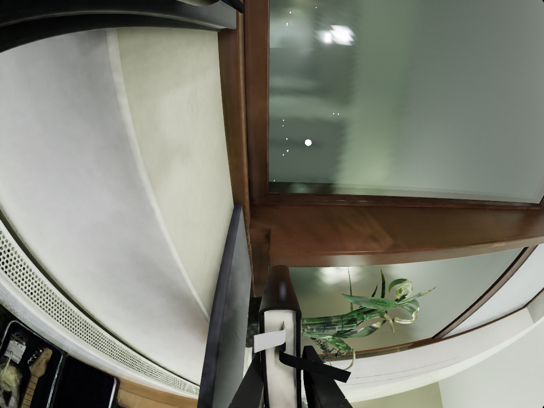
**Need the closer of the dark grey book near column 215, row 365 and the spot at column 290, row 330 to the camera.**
the spot at column 290, row 330

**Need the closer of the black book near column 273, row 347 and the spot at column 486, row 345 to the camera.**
the black book near column 273, row 347

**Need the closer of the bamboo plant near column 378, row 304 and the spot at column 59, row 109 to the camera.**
the spot at column 59, row 109

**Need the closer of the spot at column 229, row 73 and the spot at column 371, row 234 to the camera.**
the spot at column 229, row 73

